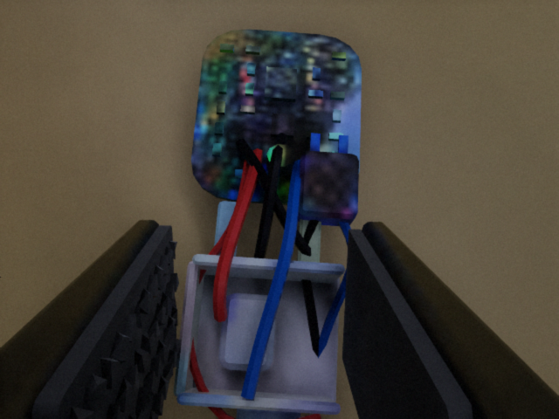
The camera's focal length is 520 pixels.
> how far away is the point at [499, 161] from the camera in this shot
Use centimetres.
15.1
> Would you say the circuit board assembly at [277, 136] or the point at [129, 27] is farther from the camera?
point at [129, 27]
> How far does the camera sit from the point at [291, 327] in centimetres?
10.4
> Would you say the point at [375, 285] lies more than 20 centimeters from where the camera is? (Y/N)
N
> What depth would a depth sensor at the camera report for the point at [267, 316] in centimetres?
8.9
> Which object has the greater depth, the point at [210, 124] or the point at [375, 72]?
point at [375, 72]
